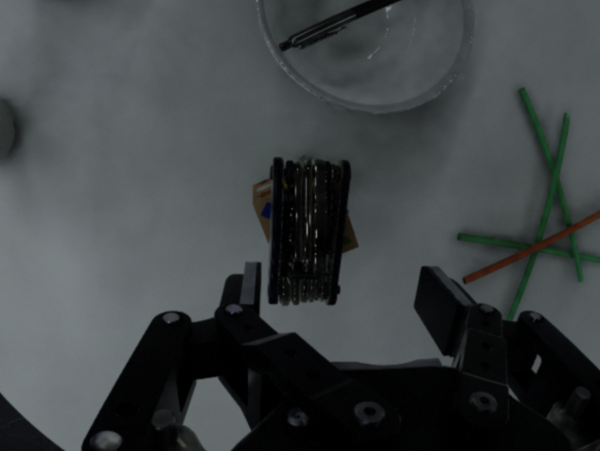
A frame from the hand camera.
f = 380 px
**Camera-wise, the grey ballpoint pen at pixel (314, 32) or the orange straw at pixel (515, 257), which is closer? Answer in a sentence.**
Between the grey ballpoint pen at pixel (314, 32) and the orange straw at pixel (515, 257), the lens is nearest to the grey ballpoint pen.

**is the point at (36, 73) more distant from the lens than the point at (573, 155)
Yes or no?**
No

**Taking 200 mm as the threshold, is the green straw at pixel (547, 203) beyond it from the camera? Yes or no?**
Yes

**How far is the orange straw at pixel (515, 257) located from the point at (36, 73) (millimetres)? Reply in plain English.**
Straight-line distance, the orange straw at pixel (515, 257) to the point at (36, 73): 501 mm.

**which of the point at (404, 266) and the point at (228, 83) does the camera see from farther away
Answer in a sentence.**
From the camera's viewpoint, the farther of the point at (404, 266) and the point at (228, 83) is the point at (404, 266).

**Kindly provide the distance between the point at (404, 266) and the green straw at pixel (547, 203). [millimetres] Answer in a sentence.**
The real-world distance between the point at (404, 266) and the green straw at pixel (547, 203) is approximately 174 mm.

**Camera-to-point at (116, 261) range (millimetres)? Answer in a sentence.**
The point at (116, 261) sits 344 mm from the camera.

